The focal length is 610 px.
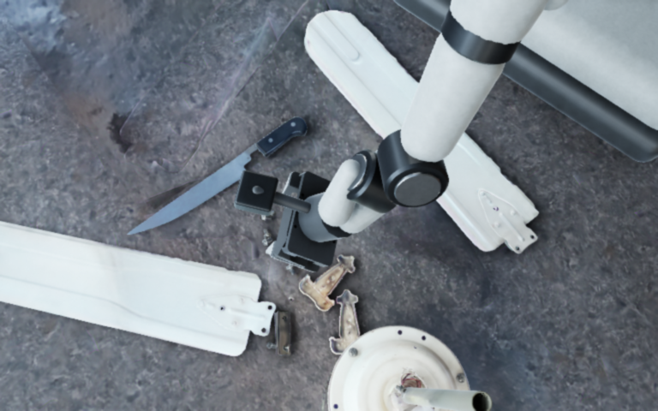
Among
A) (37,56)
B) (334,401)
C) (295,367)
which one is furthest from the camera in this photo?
(37,56)

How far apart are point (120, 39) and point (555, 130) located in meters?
0.733

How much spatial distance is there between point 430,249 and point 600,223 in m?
0.279

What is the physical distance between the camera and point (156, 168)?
0.940 meters

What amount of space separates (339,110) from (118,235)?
394 mm

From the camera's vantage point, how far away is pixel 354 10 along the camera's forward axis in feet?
3.457

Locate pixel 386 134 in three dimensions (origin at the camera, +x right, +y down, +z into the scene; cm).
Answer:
(9.2, -11.3, 97.3)

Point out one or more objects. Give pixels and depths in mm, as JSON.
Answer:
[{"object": "white fan blade", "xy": [182, 294], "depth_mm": 878}, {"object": "knife", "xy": [208, 185], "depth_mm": 932}, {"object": "flat metal plate", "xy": [285, 342], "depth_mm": 868}, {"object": "metal bracket", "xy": [322, 286], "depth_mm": 895}]

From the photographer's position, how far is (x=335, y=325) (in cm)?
88.6

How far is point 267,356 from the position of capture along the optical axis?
2.841 ft

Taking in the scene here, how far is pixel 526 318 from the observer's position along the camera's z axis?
91.1 centimetres

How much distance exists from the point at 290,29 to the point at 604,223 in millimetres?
602

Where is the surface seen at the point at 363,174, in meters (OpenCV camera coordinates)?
(0.036, -0.032, 0.632)

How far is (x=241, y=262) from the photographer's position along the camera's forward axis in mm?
904

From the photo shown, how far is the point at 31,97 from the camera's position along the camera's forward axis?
3.151 feet

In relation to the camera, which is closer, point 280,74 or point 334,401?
point 334,401

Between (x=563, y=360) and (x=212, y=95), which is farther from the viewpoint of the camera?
(x=212, y=95)

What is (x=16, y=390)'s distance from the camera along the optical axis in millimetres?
828
